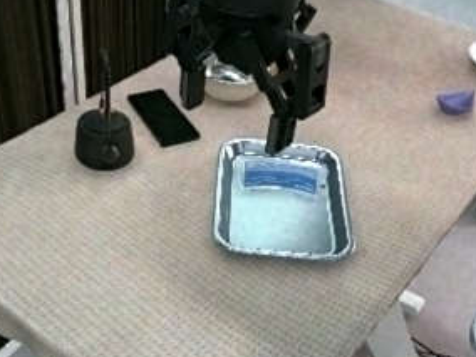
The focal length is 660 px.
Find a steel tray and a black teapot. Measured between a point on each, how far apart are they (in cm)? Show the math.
Steel tray: pixel (253, 218), depth ~ 93.0 cm
Black teapot: pixel (116, 150), depth ~ 96.6 cm
Gap across the image ~ 22.3 cm
Depth gap = 96.6 - 93.0 = 3.6 cm
Total distance = sqrt(gap across the image**2 + depth gap**2) = sqrt(22.3**2 + 3.6**2) = 22.6 cm
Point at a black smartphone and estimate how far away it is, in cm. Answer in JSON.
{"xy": [173, 128], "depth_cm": 107.7}
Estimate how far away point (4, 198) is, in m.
0.932
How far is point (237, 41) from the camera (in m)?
0.483
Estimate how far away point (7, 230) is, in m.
0.883
